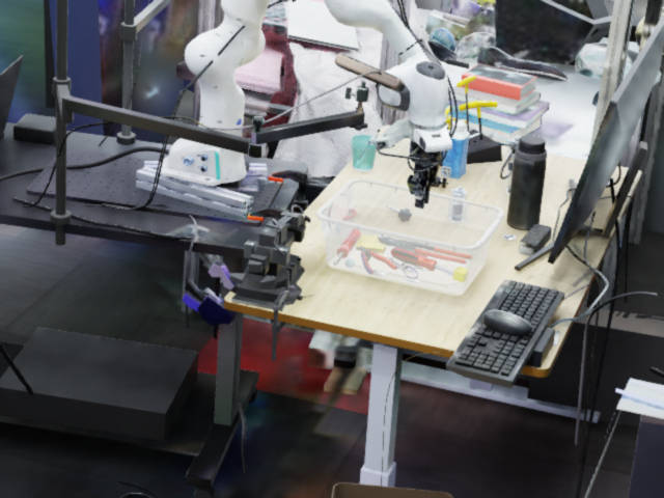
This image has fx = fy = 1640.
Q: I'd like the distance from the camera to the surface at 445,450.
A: roughly 4.6 metres
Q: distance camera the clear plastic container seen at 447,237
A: roughly 4.0 metres
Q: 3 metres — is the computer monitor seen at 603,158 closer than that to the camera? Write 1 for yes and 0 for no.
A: 0
